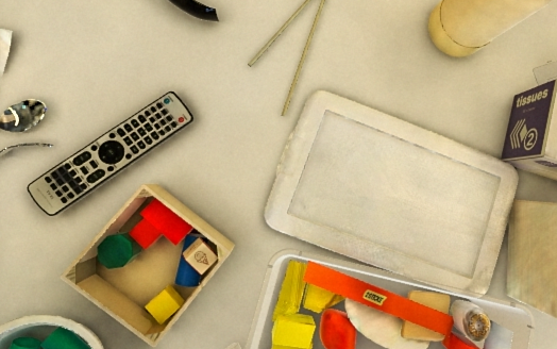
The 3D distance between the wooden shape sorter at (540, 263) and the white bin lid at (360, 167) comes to 0.269 m.
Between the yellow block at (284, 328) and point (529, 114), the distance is 0.438 m.
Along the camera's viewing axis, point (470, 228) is 0.612 m out.
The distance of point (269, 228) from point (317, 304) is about 0.118 m.
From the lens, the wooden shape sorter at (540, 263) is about 0.540 m away.
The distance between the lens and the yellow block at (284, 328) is 0.570 m.
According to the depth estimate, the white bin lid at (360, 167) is 0.611 m from the camera.
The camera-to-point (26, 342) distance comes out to 0.586 m.
